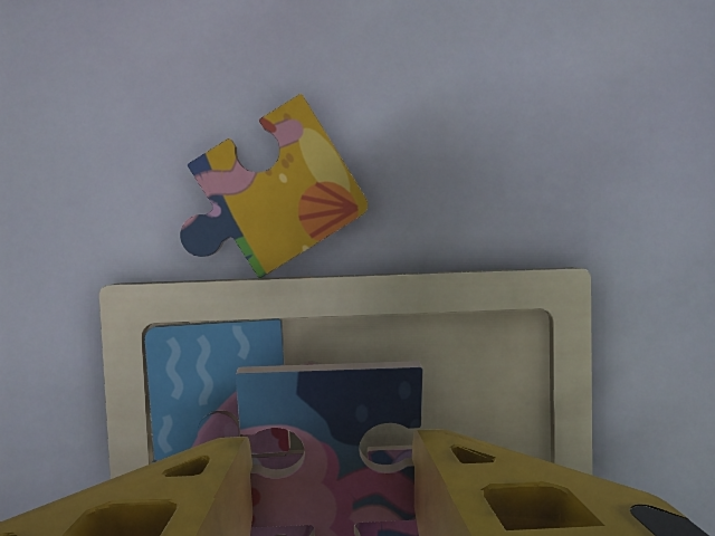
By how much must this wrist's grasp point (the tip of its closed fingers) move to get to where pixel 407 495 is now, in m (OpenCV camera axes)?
(0.013, 0.007, 0.000)

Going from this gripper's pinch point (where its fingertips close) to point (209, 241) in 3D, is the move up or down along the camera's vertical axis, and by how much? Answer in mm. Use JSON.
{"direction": "up", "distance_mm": 39}

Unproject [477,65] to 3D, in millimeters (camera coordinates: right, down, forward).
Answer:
(27, -46, 120)

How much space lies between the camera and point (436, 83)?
4.74 inches

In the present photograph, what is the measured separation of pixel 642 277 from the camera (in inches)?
4.90

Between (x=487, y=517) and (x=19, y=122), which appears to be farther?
(x=19, y=122)

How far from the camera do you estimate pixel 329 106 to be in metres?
0.12

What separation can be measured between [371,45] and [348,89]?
0.01 metres

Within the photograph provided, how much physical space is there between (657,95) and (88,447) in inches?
6.09

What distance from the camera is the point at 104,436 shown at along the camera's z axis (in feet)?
0.40

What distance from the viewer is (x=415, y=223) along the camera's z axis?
4.80 inches

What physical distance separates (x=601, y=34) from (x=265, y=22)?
7.7 cm

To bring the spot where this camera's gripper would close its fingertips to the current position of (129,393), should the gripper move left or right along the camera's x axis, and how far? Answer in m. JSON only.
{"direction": "left", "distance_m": 0.046}

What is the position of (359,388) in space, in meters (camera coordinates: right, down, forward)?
(0.000, 0.019, 0.085)

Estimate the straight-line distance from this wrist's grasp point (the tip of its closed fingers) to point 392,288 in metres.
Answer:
0.04

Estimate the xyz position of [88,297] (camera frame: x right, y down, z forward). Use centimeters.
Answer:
(-6.1, 0.7, 12.0)

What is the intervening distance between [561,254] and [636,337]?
2.7 centimetres

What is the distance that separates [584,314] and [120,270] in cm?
10.6

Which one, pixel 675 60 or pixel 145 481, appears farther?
pixel 675 60

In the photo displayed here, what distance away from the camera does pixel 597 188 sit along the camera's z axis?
12.3 centimetres

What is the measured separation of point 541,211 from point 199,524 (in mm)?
97

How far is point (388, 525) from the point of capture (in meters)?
0.12

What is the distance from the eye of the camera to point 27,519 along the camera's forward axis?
0.06 meters

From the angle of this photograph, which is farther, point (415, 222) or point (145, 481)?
point (415, 222)

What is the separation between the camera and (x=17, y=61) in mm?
117
